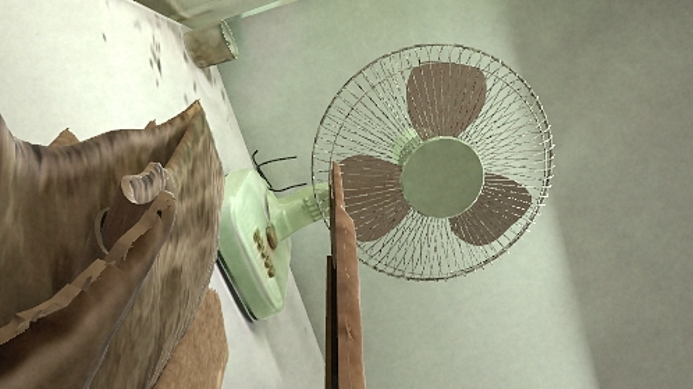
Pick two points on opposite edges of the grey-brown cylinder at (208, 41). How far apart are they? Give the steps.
Physical span: about 7.7 cm
Opposite edges: (203, 26), (216, 64)
Apparent span = sqrt((216 - 203)^2 + (64 - 26)^2) = 40 px
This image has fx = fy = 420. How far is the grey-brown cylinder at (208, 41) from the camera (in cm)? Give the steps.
Distance from the camera = focal length * physical span / apparent span = 420 * 7.7 / 40 = 80.8 cm
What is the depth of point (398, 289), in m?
1.145
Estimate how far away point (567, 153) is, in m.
1.109
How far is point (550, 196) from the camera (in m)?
1.125
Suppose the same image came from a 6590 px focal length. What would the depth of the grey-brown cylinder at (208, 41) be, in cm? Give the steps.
Distance from the camera = focal length * physical span / apparent span = 6590 * 7.7 / 40 = 1268.6 cm
